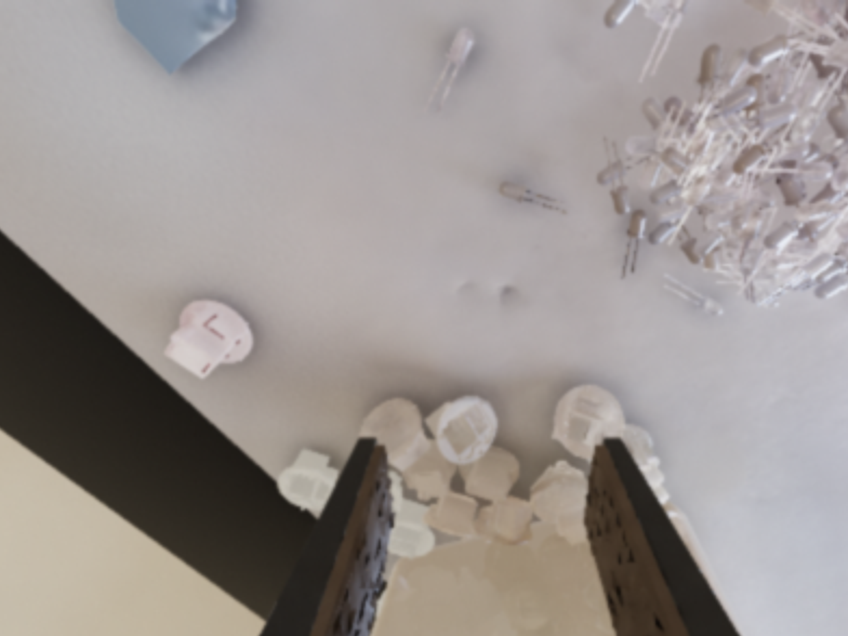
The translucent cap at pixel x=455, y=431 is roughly 2.8 centimetres across.
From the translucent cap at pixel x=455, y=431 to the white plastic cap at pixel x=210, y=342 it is 10.8 centimetres.
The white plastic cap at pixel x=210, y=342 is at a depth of 17.1 centimetres.
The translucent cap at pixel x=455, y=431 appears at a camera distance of 19.4 centimetres.
